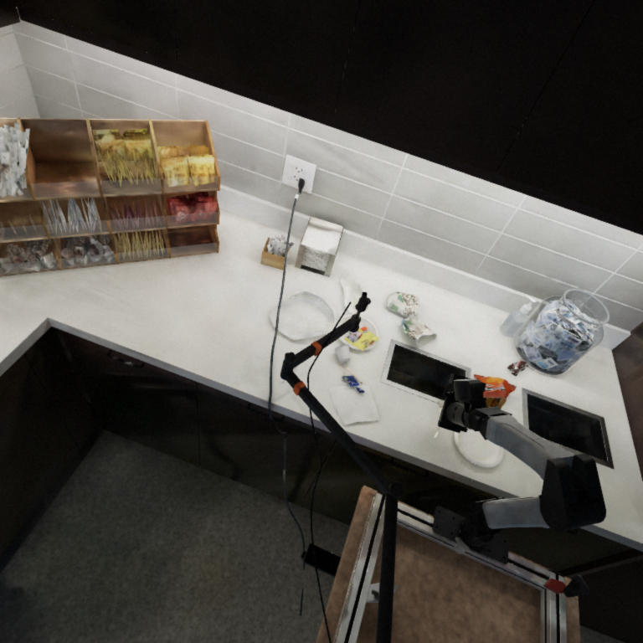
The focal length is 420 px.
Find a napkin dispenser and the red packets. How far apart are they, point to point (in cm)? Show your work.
Napkin dispenser: pixel (320, 237), depth: about 153.8 cm
Red packets: pixel (181, 203), depth: about 132.8 cm
Difference in the image plane: about 44.5 cm
Depth difference = 153.8 - 132.8 = 21.0 cm
Distance = sqrt(difference in the image plane^2 + depth difference^2) = sqrt(44.5^2 + 21.0^2) = 49.2 cm
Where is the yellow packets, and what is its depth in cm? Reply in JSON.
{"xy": [193, 163], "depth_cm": 125.3}
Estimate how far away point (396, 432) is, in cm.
121.0
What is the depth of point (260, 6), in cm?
88.3
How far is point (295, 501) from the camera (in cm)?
174.9
